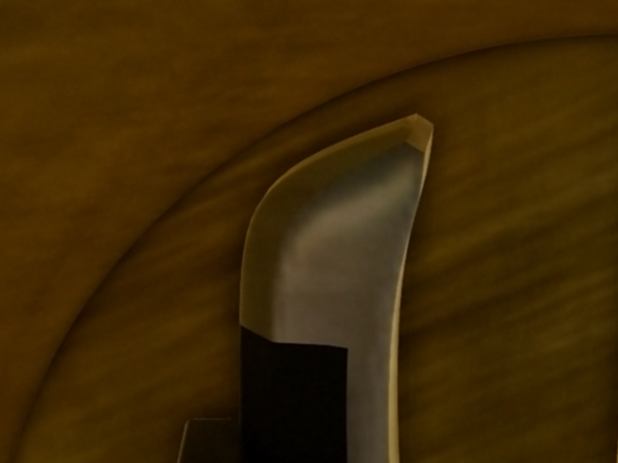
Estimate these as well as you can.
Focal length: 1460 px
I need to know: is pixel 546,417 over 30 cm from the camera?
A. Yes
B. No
B. No
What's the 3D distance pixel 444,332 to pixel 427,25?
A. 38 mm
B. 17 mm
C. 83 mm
A. 38 mm
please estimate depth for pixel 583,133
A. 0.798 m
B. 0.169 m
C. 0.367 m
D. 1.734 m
B. 0.169 m
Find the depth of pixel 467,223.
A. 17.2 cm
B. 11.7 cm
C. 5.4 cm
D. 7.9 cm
A. 17.2 cm
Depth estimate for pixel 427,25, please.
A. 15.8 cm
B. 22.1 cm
A. 15.8 cm
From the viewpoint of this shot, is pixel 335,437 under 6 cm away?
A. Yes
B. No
B. No
